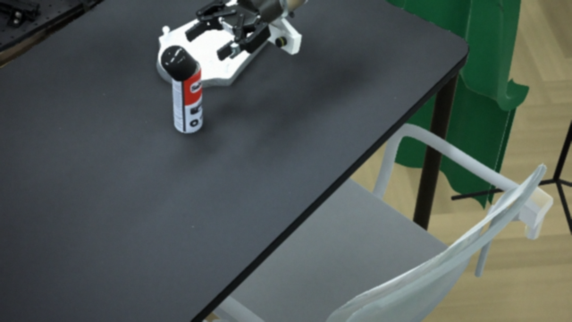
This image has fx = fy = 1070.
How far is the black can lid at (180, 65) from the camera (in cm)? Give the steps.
Actual size ≈ 6.4 cm
Edges: (165, 50), (191, 76)
Size in pixels = √((191 − 165)² + (76 − 50)²) = 37 px
Depth = focal length × actual size / size in pixels = 1070 × 6.4 / 37 = 185.1 cm
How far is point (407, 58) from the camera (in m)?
2.169
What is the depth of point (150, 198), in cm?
187.2
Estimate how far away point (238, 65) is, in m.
2.101
